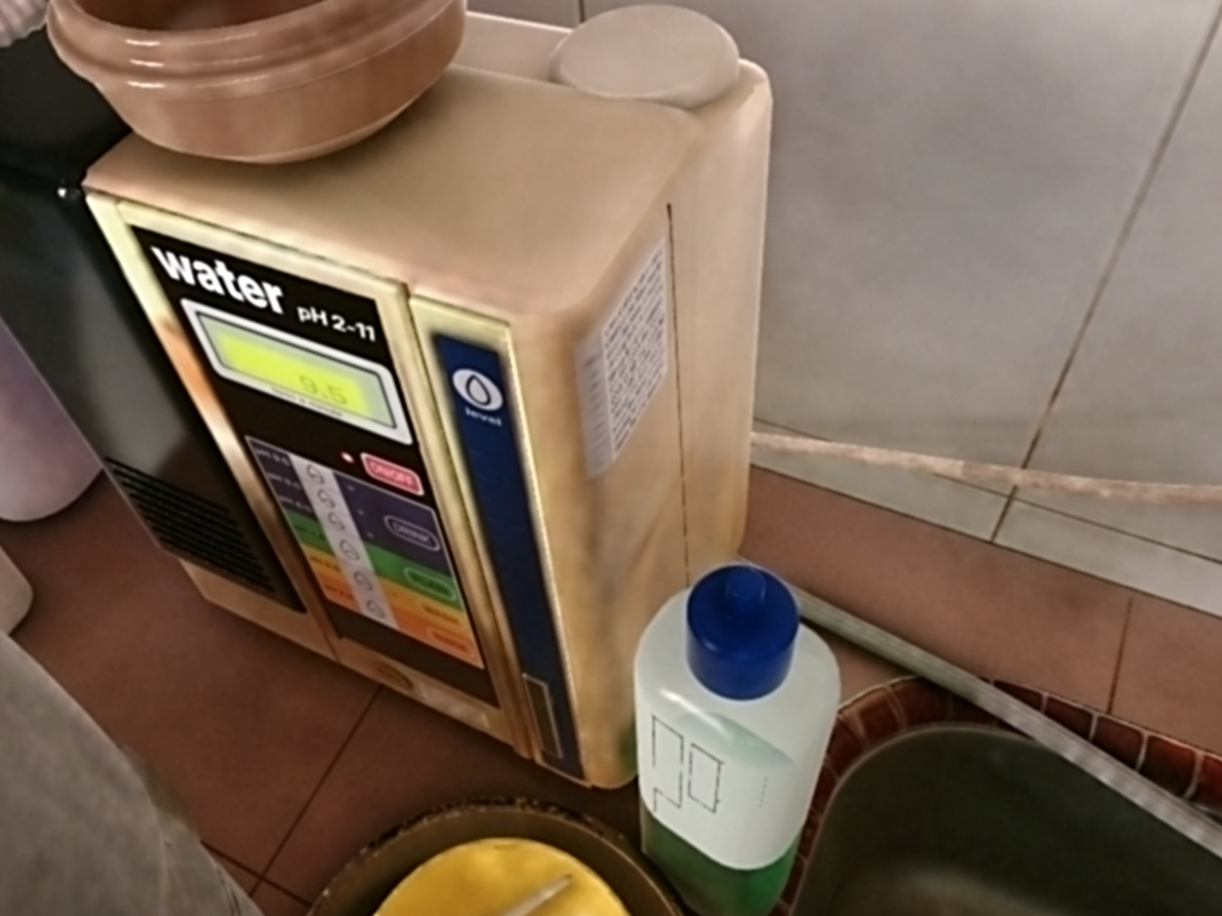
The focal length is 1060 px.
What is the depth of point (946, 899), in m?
0.551
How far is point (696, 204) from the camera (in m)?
0.266
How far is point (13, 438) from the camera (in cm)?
53.5
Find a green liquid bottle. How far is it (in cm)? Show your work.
Position in the image: (709, 797)
Opposite edges: (637, 736), (814, 788)
Apparent span = sqrt((814 - 637)**2 + (788 - 736)**2) = 184 px
Physical span ~ 5.6 cm
Depth = focal length * physical span / apparent span = 1060 * 5.6 / 184 = 32.3 cm
